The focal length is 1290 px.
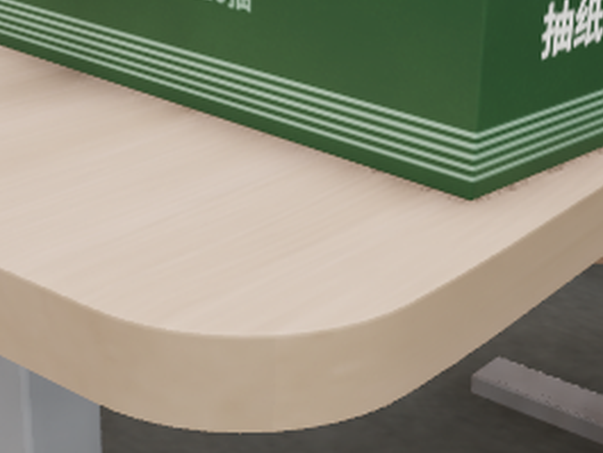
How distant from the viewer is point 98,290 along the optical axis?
0.303 meters

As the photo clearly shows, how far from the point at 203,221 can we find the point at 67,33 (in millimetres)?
152

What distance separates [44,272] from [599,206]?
164 millimetres

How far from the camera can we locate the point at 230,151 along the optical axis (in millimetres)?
395

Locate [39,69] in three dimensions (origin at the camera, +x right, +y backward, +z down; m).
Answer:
(-0.096, -0.472, -0.058)

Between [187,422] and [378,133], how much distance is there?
11.8 cm

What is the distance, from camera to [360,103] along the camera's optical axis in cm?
37.6

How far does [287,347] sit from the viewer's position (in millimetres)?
287

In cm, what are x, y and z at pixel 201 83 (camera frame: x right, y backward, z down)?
(-3.3, -42.2, -4.7)

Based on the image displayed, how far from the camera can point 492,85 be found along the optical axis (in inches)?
13.74

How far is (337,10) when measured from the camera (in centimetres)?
37.2

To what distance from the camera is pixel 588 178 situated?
0.380m

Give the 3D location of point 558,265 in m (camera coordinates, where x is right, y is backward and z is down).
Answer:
(0.073, -0.364, 0.011)

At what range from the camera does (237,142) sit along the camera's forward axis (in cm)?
40.3

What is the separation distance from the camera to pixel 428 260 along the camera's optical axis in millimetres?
323

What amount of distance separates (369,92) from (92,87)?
12.3cm
